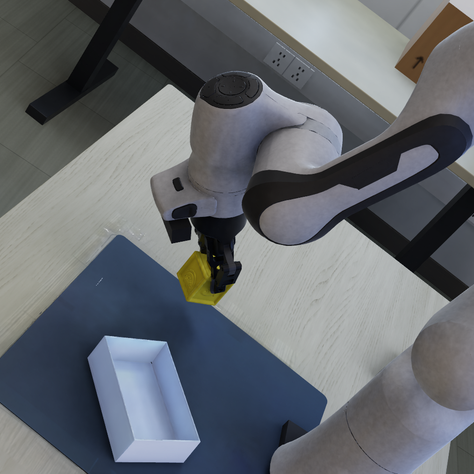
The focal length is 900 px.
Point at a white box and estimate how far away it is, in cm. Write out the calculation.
Position in the image: (161, 415)
Edges: (127, 337), (160, 462)
Apparent size = sqrt((160 - 127)^2 + (462 - 337)^2) = 129 px
Real size: about 15.8 cm
Depth = focal length * real size / apparent size = 900 * 15.8 / 129 = 110.2 cm
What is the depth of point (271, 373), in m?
1.308
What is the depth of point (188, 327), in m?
1.284
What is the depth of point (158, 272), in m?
1.339
